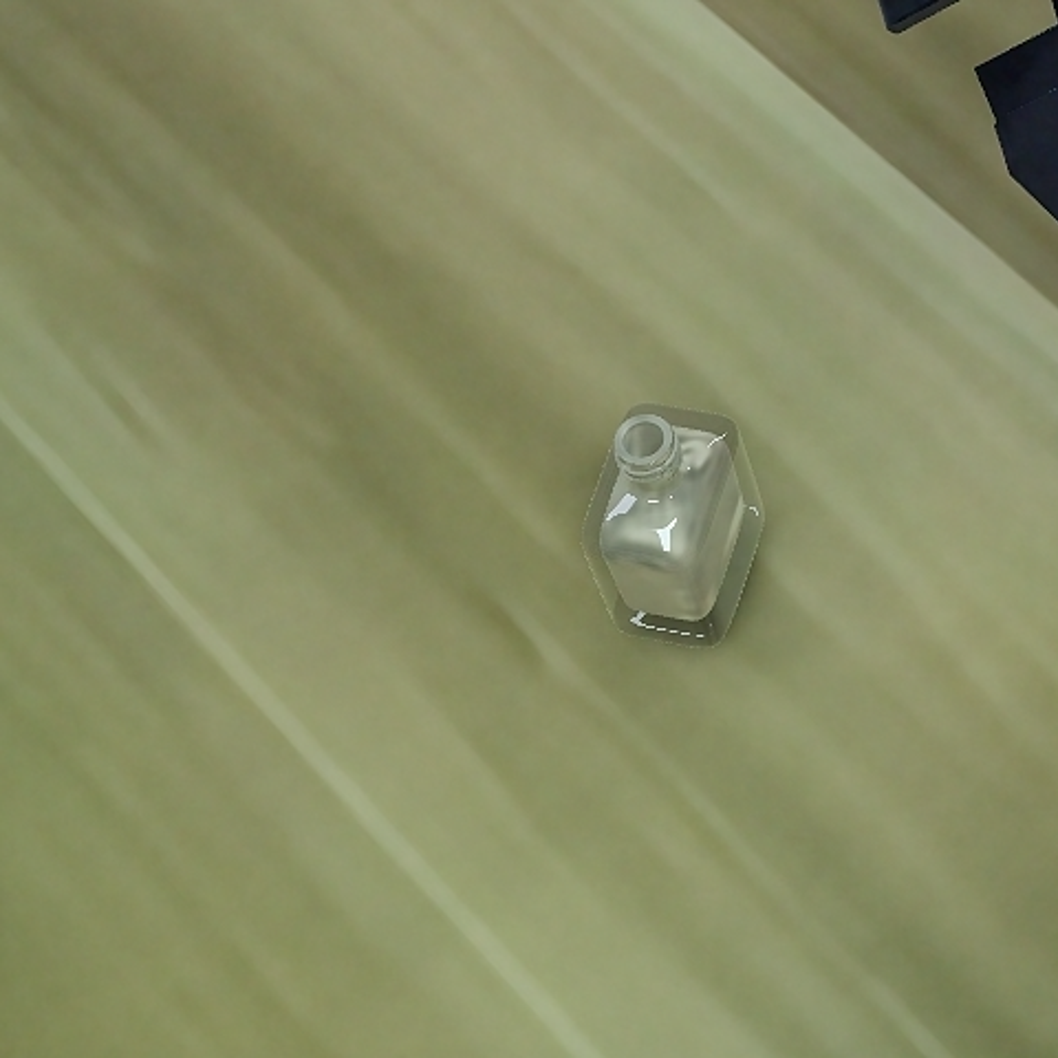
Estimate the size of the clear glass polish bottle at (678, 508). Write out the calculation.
Physical size ≈ 4.7 cm
Edges: (636, 636), (711, 412)
Size in pixels = sqrt((711 - 636)^2 + (636 - 412)^2) = 236 px
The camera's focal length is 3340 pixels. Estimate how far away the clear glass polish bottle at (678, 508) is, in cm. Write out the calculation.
Distance from the camera = focal length * physical size / size in pixels = 3340 * 4.7 / 236 = 66.5 cm
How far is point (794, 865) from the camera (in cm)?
61.5
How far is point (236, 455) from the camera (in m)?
0.681
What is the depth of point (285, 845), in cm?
63.3
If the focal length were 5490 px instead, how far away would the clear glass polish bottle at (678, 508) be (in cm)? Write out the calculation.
Distance from the camera = focal length * physical size / size in pixels = 5490 * 4.7 / 236 = 109.3 cm
